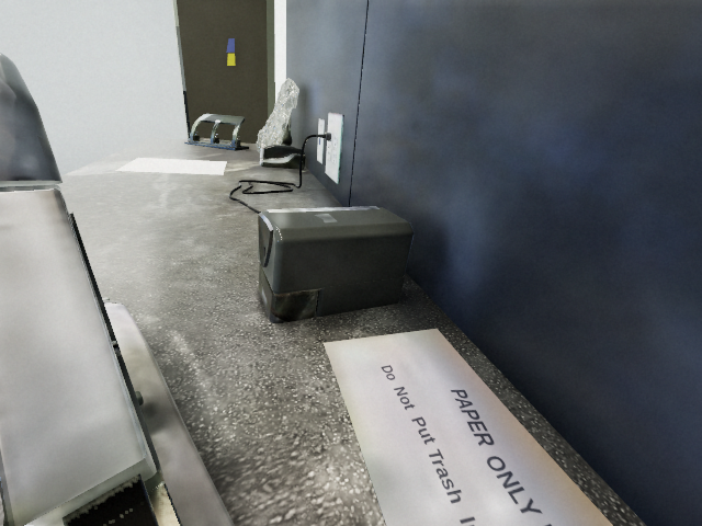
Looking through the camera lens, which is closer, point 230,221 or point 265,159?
point 230,221

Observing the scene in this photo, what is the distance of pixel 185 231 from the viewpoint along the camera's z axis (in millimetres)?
521

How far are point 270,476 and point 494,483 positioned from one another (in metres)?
0.136

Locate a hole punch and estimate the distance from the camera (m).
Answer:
(236, 145), 1.362 m

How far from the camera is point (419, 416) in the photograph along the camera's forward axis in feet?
0.785

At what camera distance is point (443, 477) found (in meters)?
0.201

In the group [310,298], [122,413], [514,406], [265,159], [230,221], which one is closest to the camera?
[122,413]

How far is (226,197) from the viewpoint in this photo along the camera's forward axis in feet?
2.357

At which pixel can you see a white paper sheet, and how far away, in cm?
(174, 167), 95.1 cm

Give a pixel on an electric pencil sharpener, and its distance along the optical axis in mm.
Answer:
[353,264], 330 mm

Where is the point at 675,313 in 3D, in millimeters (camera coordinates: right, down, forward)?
(169, 27, 173)

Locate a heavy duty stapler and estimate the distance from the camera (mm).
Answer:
[60,452], 96 mm

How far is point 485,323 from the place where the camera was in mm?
311

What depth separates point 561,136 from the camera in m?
0.229

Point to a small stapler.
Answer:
[286,158]

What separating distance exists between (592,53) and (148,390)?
0.357m

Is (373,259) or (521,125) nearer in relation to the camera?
(521,125)

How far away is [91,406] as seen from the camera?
10.6 centimetres

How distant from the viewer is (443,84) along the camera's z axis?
1.170 feet

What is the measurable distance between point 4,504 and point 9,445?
1.5cm

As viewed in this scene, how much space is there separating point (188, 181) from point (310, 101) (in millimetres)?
466

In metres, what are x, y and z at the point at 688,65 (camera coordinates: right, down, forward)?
(0.166, -0.098, 0.164)
